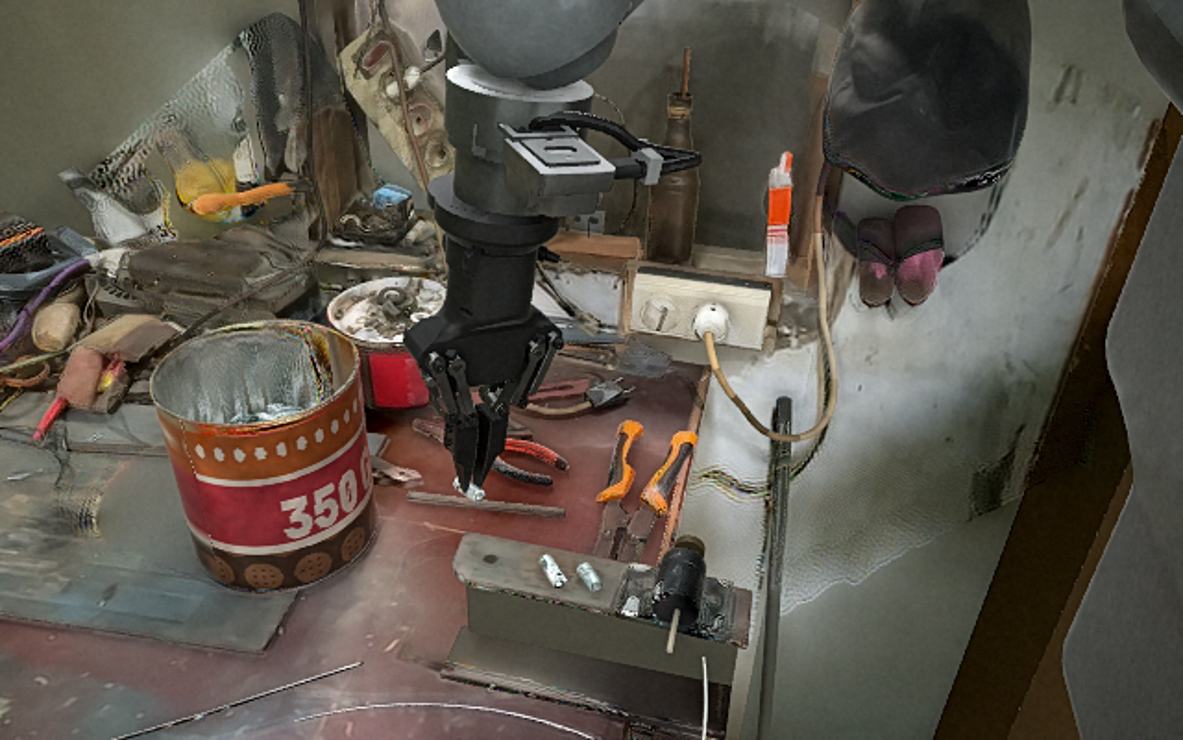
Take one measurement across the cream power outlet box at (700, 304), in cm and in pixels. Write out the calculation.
Physical size ≈ 15.9 cm
Edges: (627, 294), (778, 315)
Apparent size = √((778 − 627)² + (315 − 294)²) = 152 px
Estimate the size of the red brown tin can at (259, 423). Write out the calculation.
Physical size ≈ 21.6 cm
Edges: (247, 321), (281, 591)
Apparent size = √((281 − 247)² + (591 − 321)²) = 272 px
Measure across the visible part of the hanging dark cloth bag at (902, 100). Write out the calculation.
Physical size ≈ 15.7 cm
Edges: (824, 100), (1029, 100)
Apparent size = 1029 − 824 = 205 px
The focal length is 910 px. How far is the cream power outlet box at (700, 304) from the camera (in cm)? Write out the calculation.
Depth = focal length × physical size ÷ apparent size = 910 × 15.9 ÷ 152 = 95.2 cm
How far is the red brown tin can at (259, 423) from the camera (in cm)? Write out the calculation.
Depth = focal length × physical size ÷ apparent size = 910 × 21.6 ÷ 272 = 72.3 cm
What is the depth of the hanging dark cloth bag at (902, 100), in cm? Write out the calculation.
Depth = focal length × physical size ÷ apparent size = 910 × 15.7 ÷ 205 = 69.7 cm
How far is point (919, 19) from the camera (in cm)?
70.3
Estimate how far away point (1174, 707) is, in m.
0.354
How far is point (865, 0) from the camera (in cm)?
74.9
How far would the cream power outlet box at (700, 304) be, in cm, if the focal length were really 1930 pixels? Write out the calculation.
Depth = focal length × physical size ÷ apparent size = 1930 × 15.9 ÷ 152 = 201.9 cm
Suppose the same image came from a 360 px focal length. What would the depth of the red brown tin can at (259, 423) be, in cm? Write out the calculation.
Depth = focal length × physical size ÷ apparent size = 360 × 21.6 ÷ 272 = 28.6 cm
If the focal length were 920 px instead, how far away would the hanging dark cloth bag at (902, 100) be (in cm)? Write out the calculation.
Depth = focal length × physical size ÷ apparent size = 920 × 15.7 ÷ 205 = 70.5 cm
